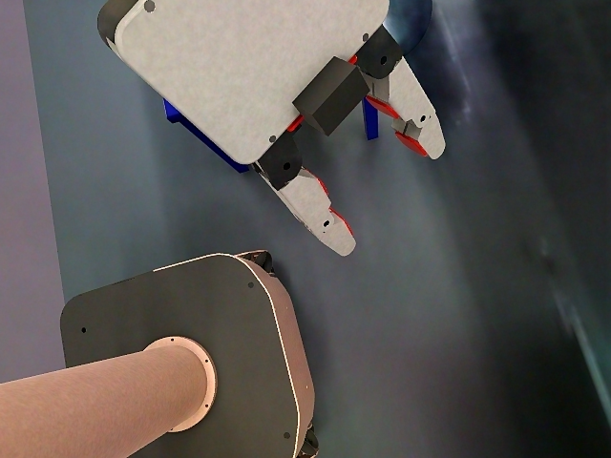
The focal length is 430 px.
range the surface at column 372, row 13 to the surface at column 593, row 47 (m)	1.138
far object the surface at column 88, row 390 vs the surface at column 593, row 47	surface at column 593, row 47
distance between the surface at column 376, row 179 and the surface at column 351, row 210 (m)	0.106
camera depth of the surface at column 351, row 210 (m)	1.148
